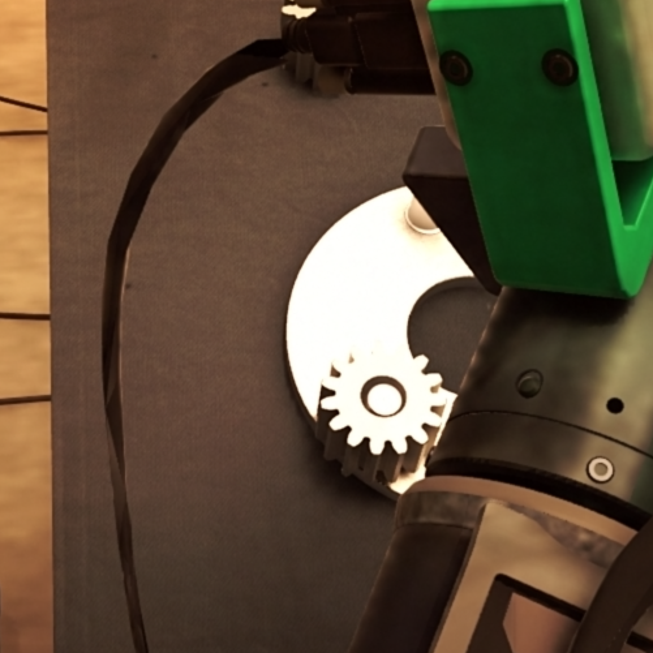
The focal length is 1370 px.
- Find the depth of the spot at pixel (369, 589).
1. 45.7 cm
2. 90.9 cm
- 1. 45.7 cm
- Judging by depth only, is the spot at pixel (439, 192) nearer to the viewer than the spot at pixel (398, 127)?
1. Yes
2. No
- 1. Yes
- How far from the camera would you say the spot at pixel (377, 383) is?
1. 146.7 cm
2. 262.6 cm
3. 81.9 cm
4. 45.8 cm
- 4. 45.8 cm
- is the spot at pixel (137, 304) further away than 30 cm from cam
1. No
2. Yes
- 2. Yes
- What's the range from the camera to the spot at pixel (95, 11)?
1. 36.4 cm
2. 56.9 cm
- 2. 56.9 cm
